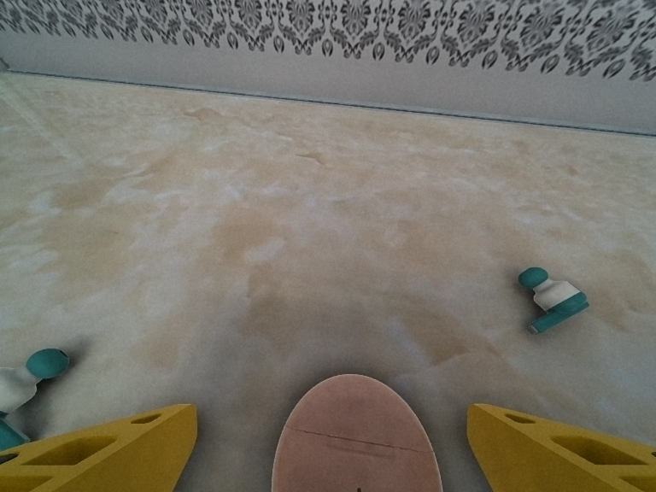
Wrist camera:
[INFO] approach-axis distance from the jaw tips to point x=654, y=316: 37mm
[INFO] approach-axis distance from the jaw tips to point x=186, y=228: 70mm
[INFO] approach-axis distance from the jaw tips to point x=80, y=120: 163mm
